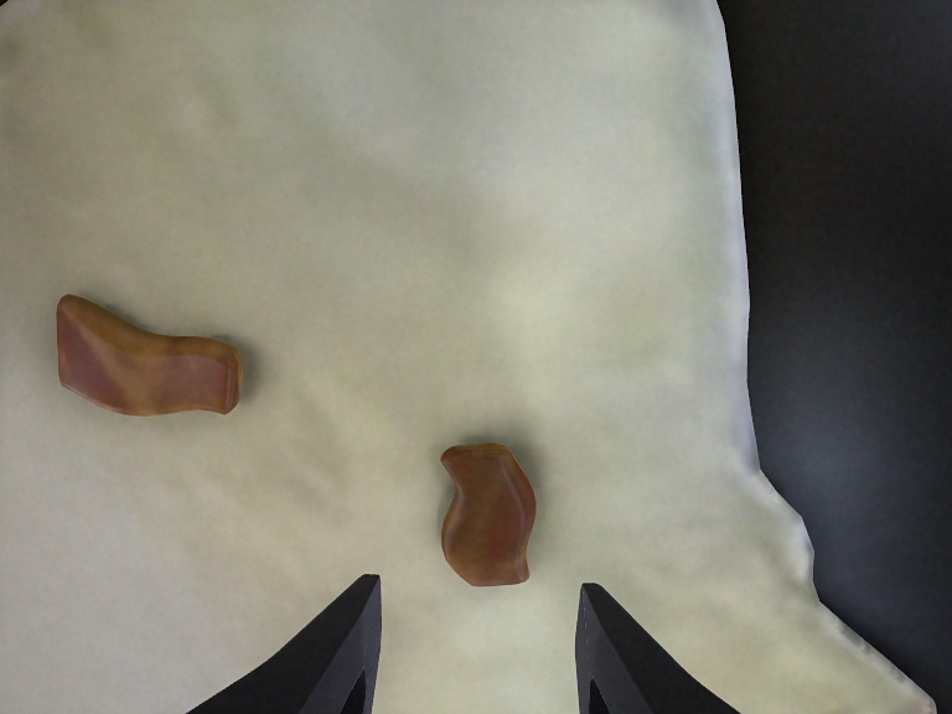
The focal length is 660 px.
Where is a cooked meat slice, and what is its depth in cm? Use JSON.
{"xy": [502, 489], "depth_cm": 11.7}
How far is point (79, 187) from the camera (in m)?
0.11
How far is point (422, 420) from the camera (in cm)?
11.9
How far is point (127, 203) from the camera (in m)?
0.11
